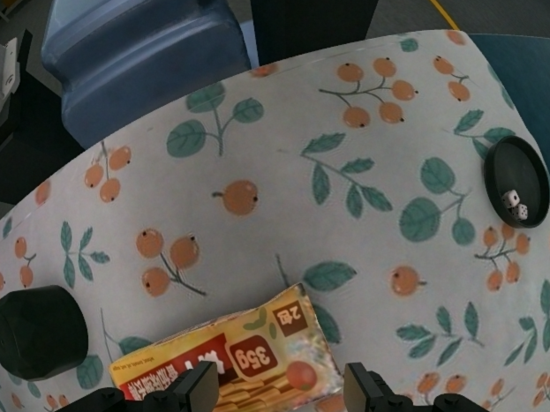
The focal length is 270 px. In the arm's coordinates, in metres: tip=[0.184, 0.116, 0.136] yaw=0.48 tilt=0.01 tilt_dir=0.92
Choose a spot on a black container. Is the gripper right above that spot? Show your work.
Black container: pixel (55, 326)
Where the gripper would land: (281, 357)
Gap right in the image ≈ -0.166 m
Gap up in the image ≈ 0.004 m
Image right, in the arm's axes = (cos(yaw), sin(yaw)) = (cos(0.48), sin(0.48)) = (0.887, 0.462)
Image up, in the arm's axes = (-sin(yaw), cos(yaw)) = (-0.462, 0.887)
Move = gap right × image right + gap up × image up = -0.166 × (0.887, 0.462) + 0.004 × (-0.462, 0.887) = (-0.149, -0.073) m
Goal = tip + move = (0.184, 0.116) + (-0.149, -0.073) = (0.035, 0.043) m
Distance to move = √((-0.149)² + (-0.073)²) = 0.166 m
Lined up (within 0.02 m)? 0.166 ≥ 0.02, so no
